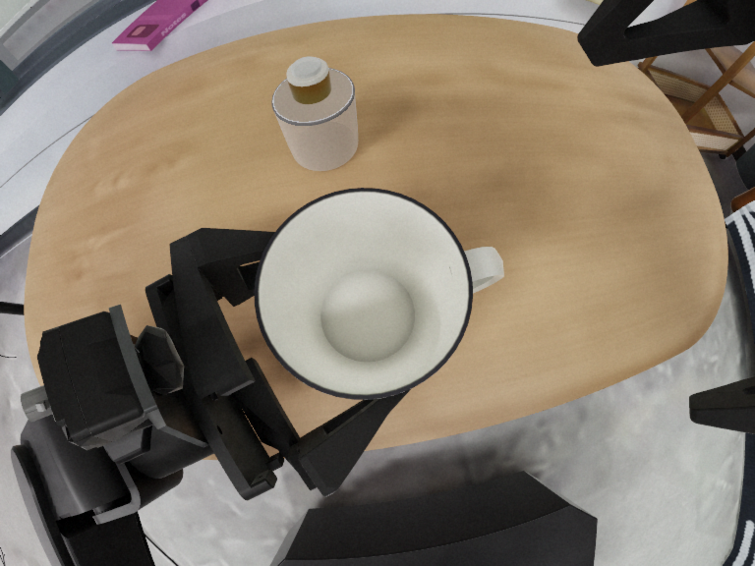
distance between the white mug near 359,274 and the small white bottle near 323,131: 121 millimeters
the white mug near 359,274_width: 80 millimeters
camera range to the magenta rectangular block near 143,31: 428 millimeters
